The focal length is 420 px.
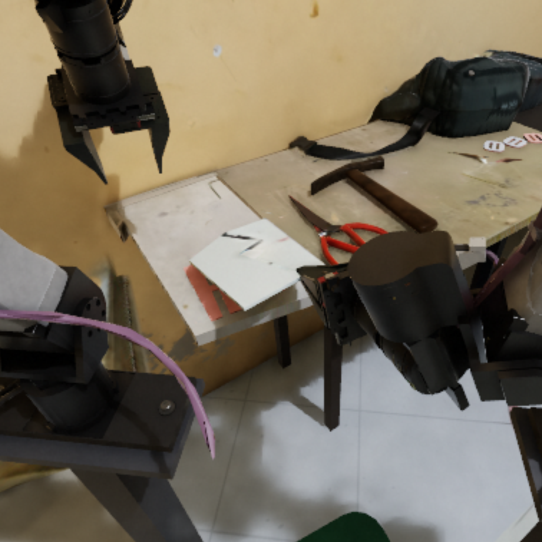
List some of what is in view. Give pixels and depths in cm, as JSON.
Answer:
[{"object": "red handled scissors", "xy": [321, 224], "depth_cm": 63.1}, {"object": "dark bag", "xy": [443, 108], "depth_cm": 79.3}, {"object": "white board", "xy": [250, 261], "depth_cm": 52.0}, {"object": "brown wooden handled hammer", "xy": [413, 215], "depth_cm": 61.1}]

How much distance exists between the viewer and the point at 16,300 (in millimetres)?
315

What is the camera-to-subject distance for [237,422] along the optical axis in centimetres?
111.6

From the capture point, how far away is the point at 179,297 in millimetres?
553

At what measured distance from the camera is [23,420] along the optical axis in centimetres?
43.0

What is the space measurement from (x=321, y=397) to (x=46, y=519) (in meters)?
0.667

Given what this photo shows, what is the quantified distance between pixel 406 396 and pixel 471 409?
168 mm

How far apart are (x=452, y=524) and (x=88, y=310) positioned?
908 mm

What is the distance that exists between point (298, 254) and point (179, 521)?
45.6 cm

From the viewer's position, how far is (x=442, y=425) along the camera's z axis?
104.3 centimetres

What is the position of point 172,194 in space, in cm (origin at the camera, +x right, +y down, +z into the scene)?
(-16.7, -13.7, 74.8)

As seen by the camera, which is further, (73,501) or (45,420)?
(73,501)

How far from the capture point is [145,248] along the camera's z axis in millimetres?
637

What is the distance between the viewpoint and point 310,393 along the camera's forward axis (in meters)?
1.152

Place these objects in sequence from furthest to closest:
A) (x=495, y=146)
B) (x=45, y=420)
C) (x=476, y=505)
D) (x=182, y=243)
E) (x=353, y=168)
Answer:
(x=476, y=505), (x=495, y=146), (x=353, y=168), (x=182, y=243), (x=45, y=420)

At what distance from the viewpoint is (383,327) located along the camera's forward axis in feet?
0.956

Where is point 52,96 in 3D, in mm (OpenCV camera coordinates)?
(-235, -192, 473)

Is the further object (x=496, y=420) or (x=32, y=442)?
(x=496, y=420)
